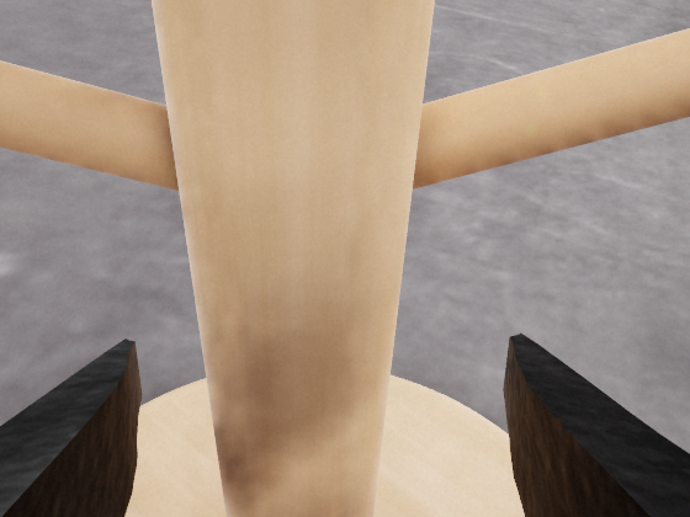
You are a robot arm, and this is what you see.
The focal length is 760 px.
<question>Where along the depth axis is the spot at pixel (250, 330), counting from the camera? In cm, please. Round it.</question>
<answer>8 cm</answer>
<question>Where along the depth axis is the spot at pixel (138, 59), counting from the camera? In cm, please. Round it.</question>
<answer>39 cm</answer>
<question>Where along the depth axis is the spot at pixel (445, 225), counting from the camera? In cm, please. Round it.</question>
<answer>30 cm</answer>
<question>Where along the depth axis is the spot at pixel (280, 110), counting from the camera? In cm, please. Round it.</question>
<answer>6 cm</answer>
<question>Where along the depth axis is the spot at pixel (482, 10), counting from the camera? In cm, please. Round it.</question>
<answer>44 cm</answer>
